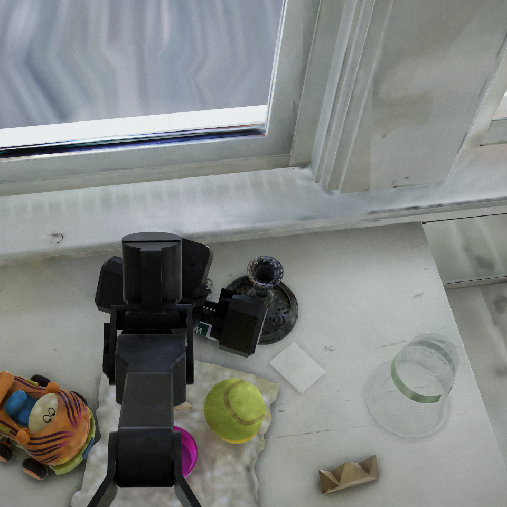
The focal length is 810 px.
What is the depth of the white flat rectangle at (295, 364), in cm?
92.0
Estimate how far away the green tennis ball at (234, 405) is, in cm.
81.0
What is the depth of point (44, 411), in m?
0.833
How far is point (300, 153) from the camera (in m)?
0.973
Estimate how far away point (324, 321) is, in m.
0.960
